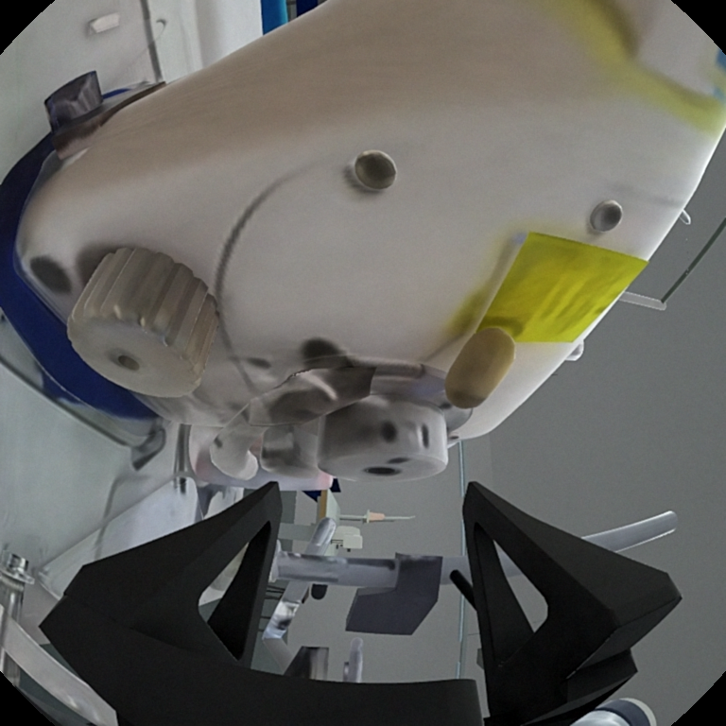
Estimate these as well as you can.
Operator: camera to the sewing machine dial at (115, 324) distance pls
In millimeters, please.
Robot: 57 mm
Operator: What is the distance between the camera and pixel (348, 346), in millimeters?
Robot: 99 mm
Operator: Please report the distance between the lens and pixel (142, 502). In millimeters, please.
Robot: 166 mm
Operator: Would you say pixel (181, 536) lies more than 100 mm from where the camera is?
Robot: no
Operator: The sewing machine dial at (115, 324) to pixel (167, 506), how far, in millimeters?
Robot: 185 mm
Operator: Give me the difference in range between pixel (405, 344) and pixel (436, 272), the first being farther. In millimeters, please.
Robot: 26 mm
Operator: Quick one: depth of pixel (167, 506), in millimeters?
Robot: 184 mm
Operator: Taking depth into account, what's the distance between pixel (436, 272) and pixel (142, 502), in millimeters?
Robot: 217 mm
